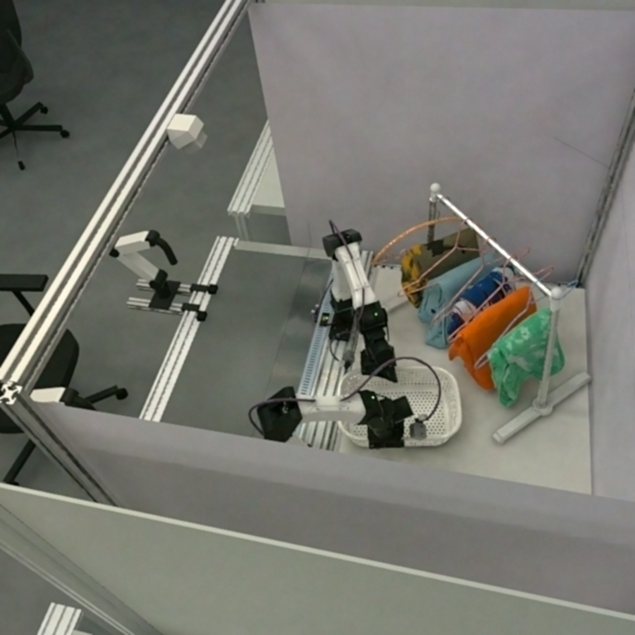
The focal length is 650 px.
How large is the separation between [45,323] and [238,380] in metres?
1.116

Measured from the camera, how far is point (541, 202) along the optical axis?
2.057 metres

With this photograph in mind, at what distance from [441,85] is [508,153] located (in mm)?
302

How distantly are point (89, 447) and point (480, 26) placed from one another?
136.1 cm

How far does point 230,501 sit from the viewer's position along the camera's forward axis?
1190mm

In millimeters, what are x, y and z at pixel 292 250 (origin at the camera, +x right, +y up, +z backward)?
(-94, 249, -2436)

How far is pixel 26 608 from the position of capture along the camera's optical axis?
2.482 meters

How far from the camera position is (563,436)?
6.204 ft

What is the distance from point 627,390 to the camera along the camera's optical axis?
1.558 meters

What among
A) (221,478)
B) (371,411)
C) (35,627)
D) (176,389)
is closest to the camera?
(221,478)

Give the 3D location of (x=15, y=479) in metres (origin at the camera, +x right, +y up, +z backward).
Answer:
(-1.305, -0.702, -2.818)

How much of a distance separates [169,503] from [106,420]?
33.1cm

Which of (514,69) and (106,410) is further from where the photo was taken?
(106,410)

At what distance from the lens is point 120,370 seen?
3.119 meters

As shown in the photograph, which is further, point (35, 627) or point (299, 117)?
point (35, 627)

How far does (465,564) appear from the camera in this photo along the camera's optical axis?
1179 millimetres

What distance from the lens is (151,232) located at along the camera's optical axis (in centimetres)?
211.5

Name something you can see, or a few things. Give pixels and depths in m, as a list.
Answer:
- orange hanger (392, 242): 1.953 m
- clothes rack (541, 403): 1.909 m
